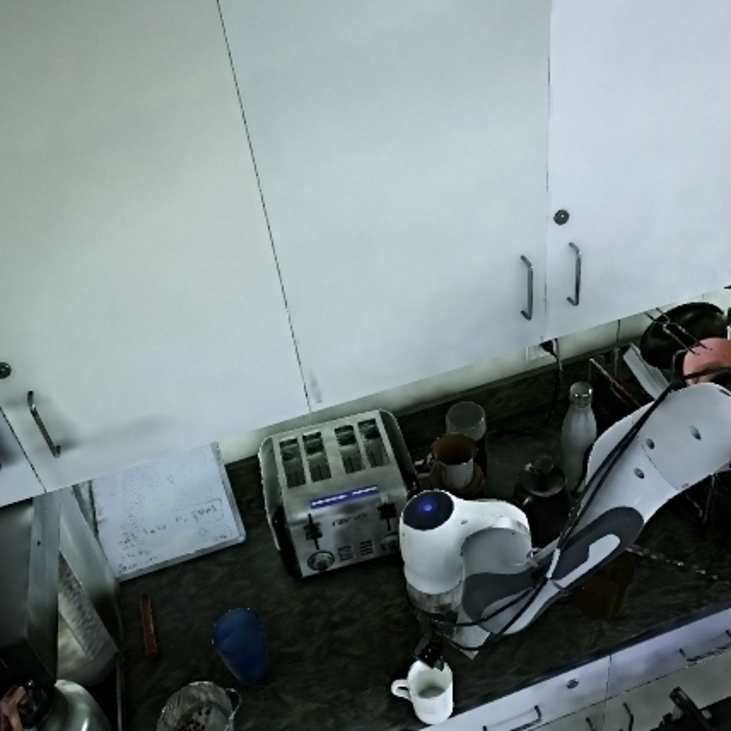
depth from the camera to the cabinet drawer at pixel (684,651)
approx. 1.48 m
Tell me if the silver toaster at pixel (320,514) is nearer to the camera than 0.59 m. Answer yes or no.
no
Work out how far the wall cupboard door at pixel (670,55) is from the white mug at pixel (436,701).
approx. 1.02 m
